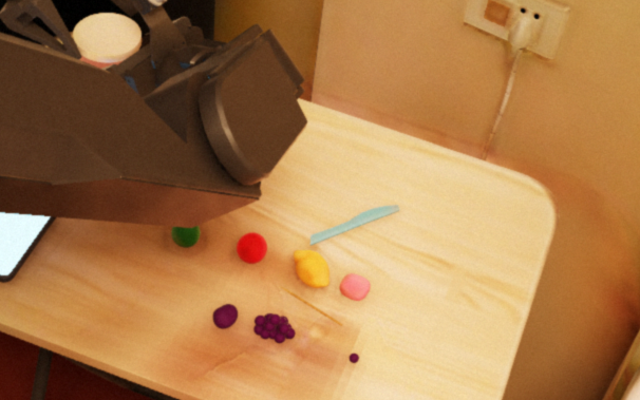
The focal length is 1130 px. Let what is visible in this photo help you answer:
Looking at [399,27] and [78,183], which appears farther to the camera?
[399,27]

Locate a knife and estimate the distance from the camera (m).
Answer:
(389,209), 1.156 m

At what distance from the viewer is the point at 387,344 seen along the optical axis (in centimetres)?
104.7

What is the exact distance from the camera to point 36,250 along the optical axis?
108.2 cm

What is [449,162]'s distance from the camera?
121.7cm

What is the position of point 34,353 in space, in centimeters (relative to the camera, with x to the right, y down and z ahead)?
(-45.3, 24.3, 179.9)

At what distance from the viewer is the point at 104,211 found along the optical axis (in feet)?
2.40

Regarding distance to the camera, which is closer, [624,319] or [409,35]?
[409,35]

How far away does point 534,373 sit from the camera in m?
1.68

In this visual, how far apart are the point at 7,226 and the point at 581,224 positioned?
730 millimetres

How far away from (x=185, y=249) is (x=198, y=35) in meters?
0.23

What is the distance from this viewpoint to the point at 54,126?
61.8 centimetres

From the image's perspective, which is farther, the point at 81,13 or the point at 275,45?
the point at 81,13

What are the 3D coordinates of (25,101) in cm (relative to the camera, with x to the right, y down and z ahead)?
(-15.5, -5.2, 60.1)

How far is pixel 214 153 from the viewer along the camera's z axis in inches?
31.33

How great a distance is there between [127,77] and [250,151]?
36.8cm

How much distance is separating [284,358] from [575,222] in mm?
571

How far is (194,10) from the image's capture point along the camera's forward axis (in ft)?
5.28
